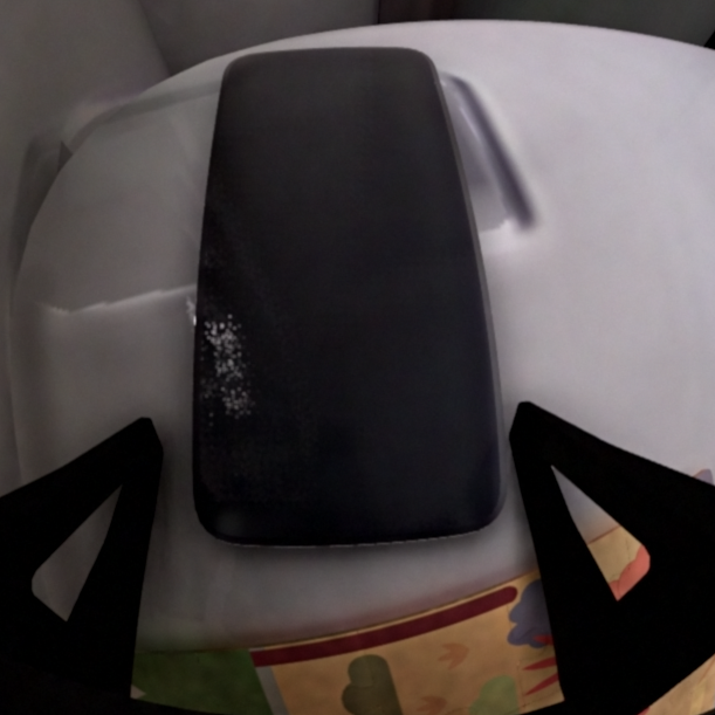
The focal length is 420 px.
Point (582, 297) or the black phone at (290, 417), which one's closer?
the black phone at (290, 417)
Looking at this photo, what's the depth of point (482, 556)?
112 mm
depth from camera for point (221, 693)
96 mm
Report the depth value at point (361, 84).
127 mm
